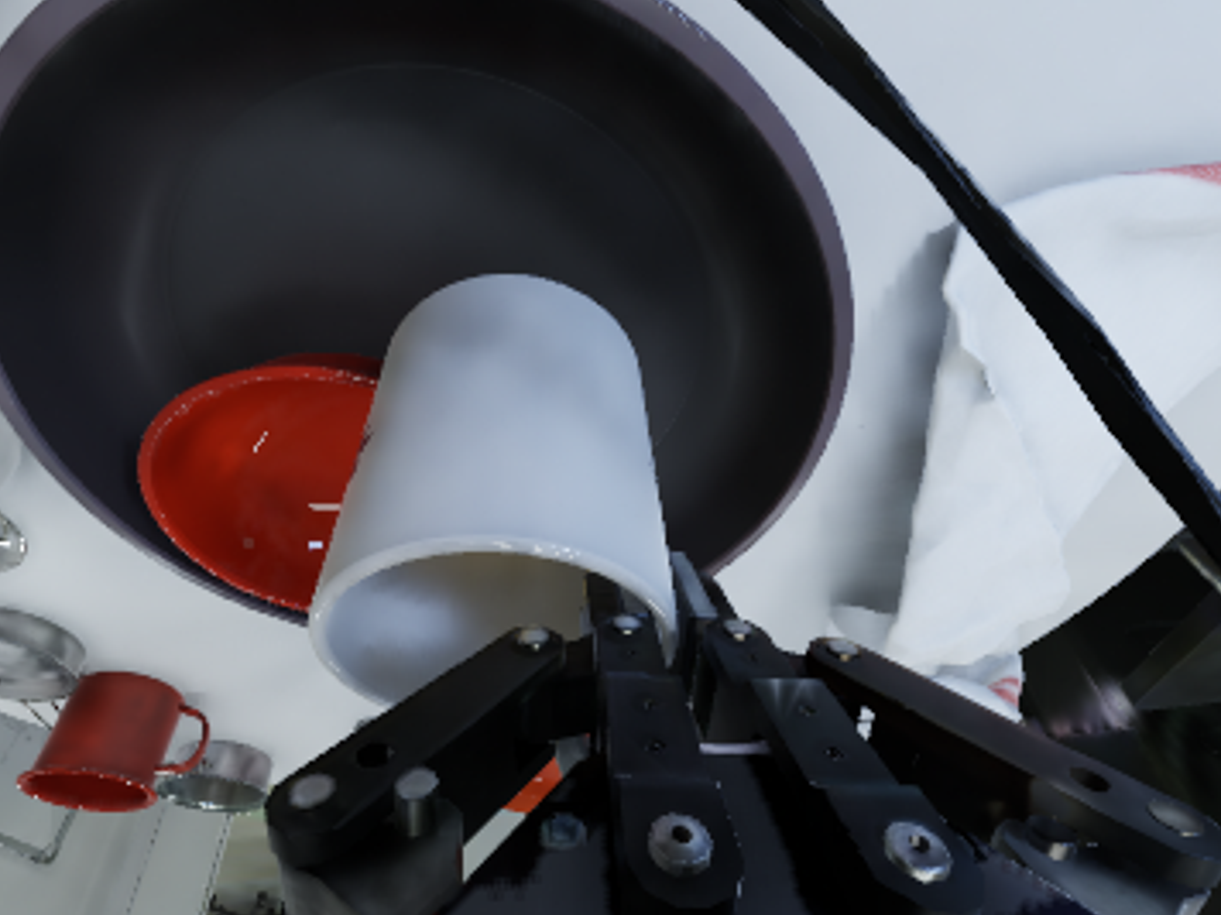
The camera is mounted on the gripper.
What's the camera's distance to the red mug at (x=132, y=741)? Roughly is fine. Depth: 47cm.
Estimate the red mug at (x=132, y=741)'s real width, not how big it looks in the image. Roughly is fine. It measures about 8cm.
